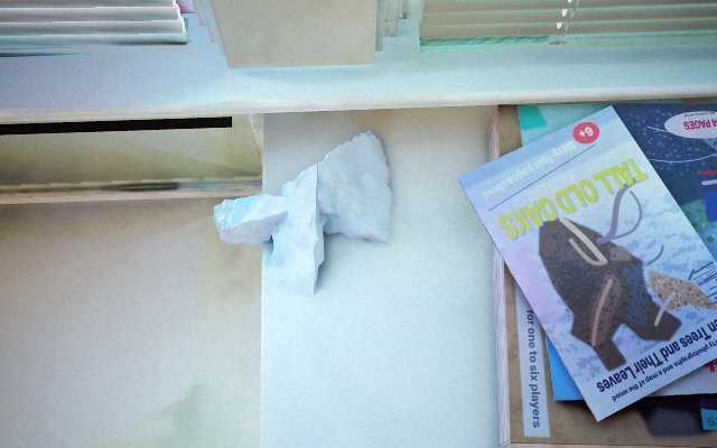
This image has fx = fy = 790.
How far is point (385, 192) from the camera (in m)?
0.715
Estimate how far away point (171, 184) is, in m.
0.938
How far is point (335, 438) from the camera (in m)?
0.652
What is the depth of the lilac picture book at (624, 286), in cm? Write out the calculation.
Actual size ≈ 22.2 cm
Edge pixels: (539, 139), (677, 378)
Apparent size = √((677 - 539)² + (378 - 139)²) = 276 px
Depth = focal length × actual size / apparent size = 790 × 22.2 / 276 = 63.5 cm
